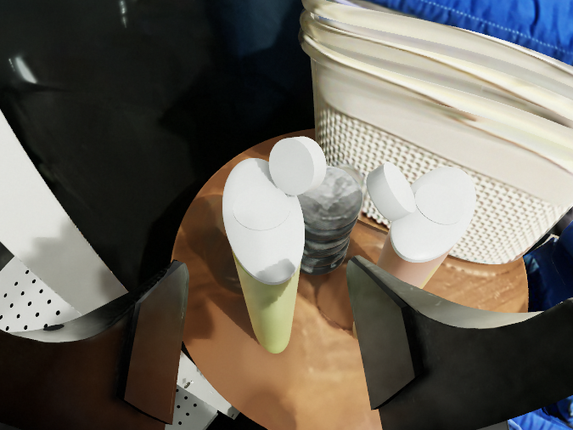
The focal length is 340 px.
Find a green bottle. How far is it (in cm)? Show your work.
Position in the image: (278, 222)
Edges: (225, 231), (303, 248)
Size in pixels = √((303 − 225)² + (248 − 231)²) = 80 px
Actual size ≈ 5.0 cm
Depth = focal length × actual size ÷ size in pixels = 340 × 5.0 ÷ 80 = 21.2 cm
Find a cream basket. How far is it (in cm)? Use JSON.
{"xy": [461, 79], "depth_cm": 22.9}
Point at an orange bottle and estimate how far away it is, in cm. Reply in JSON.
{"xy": [420, 227], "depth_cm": 20.5}
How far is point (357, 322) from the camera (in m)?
0.13
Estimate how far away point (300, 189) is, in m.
0.22
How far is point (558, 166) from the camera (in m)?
0.23
